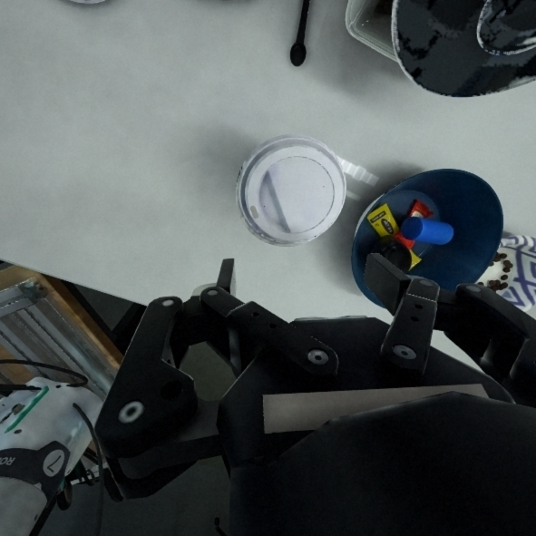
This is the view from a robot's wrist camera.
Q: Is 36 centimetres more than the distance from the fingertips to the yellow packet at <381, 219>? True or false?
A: true
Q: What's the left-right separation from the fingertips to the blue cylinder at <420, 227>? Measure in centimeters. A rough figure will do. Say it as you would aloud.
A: right by seventeen centimetres
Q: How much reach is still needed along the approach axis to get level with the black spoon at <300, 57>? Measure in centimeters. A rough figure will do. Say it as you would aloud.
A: seventeen centimetres
